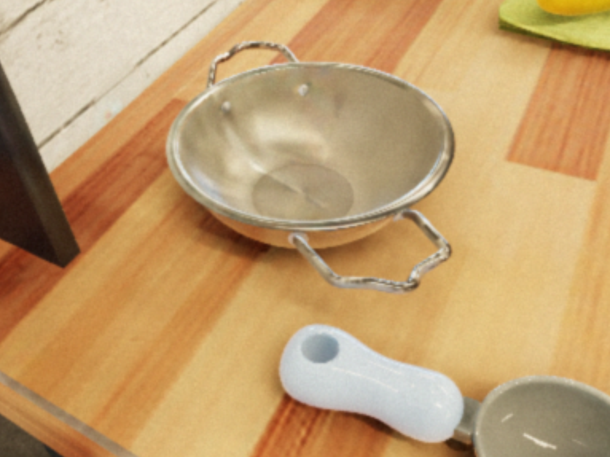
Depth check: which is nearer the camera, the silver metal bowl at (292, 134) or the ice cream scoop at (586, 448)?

the ice cream scoop

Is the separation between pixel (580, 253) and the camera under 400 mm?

yes

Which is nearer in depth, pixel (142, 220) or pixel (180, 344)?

pixel (180, 344)

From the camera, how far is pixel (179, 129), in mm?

208 mm

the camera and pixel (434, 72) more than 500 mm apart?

no

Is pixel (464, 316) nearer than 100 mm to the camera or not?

no

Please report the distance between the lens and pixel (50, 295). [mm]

188 mm

